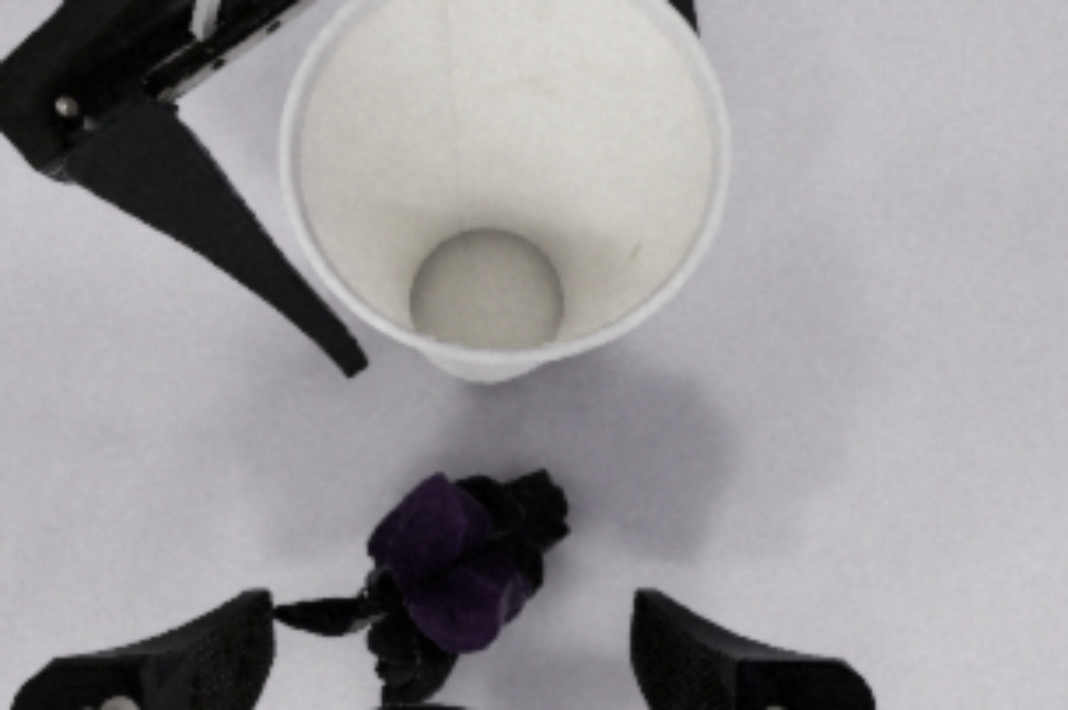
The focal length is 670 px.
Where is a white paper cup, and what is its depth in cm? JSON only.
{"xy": [572, 152], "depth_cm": 18.4}
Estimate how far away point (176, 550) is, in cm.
23.8
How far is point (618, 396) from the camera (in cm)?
24.2
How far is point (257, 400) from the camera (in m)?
0.24
